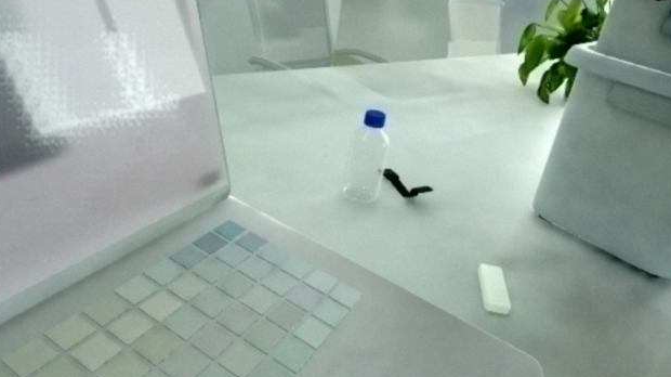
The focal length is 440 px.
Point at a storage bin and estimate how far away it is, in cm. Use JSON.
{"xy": [656, 182], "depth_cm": 60.1}
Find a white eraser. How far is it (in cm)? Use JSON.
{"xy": [500, 299], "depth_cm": 54.8}
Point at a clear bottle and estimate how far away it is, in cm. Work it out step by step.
Location: (370, 142)
Edges: (359, 202), (372, 128)
Apparent span = sqrt((372 - 359)**2 + (202 - 128)**2) = 75 px
True span ~ 11.9 cm
Distance = focal length * true span / apparent span = 440 * 11.9 / 75 = 69.8 cm
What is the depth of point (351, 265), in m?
0.290
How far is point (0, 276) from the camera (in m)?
0.198
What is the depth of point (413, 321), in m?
0.261
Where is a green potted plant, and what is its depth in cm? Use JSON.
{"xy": [586, 23], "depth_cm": 128.4}
